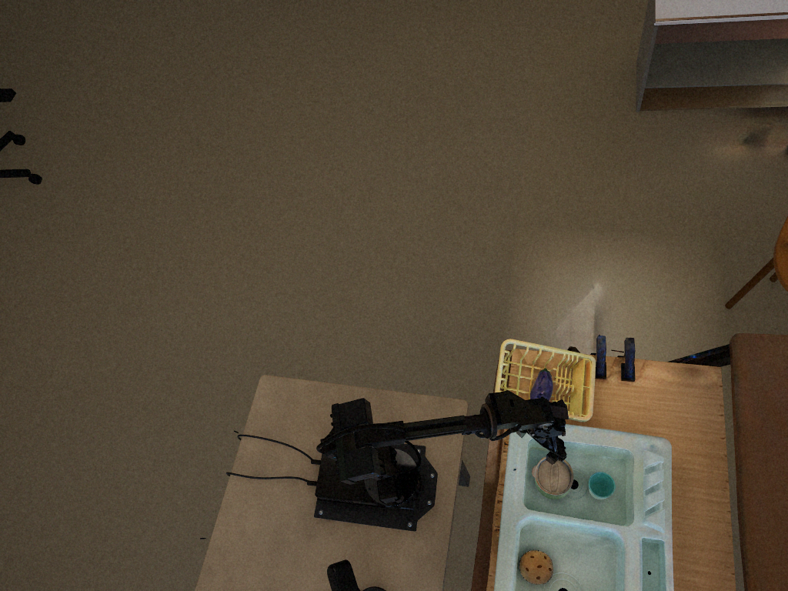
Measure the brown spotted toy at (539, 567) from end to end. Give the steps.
Physical span ≈ 5.4 cm
Endpoints: (519, 567), (553, 567)
Span in pixels = 553 - 519 = 34 px
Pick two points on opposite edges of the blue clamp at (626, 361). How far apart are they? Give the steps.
Physical span ≈ 8.1 cm
Endpoints: (626, 338), (626, 380)
Span in pixels = 380 - 338 = 42 px
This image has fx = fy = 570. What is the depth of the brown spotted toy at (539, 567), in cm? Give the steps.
Depth = focal length * physical span / span in pixels = 570 * 5.4 / 34 = 90.5 cm
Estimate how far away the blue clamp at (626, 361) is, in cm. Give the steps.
Depth = focal length * physical span / span in pixels = 570 * 8.1 / 42 = 109.9 cm
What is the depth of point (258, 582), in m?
1.082
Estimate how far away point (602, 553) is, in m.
0.947
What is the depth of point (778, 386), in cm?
94.4
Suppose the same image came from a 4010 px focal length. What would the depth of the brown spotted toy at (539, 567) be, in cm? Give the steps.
Depth = focal length * physical span / span in pixels = 4010 * 5.4 / 34 = 636.9 cm
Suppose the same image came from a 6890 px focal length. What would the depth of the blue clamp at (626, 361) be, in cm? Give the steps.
Depth = focal length * physical span / span in pixels = 6890 * 8.1 / 42 = 1328.8 cm
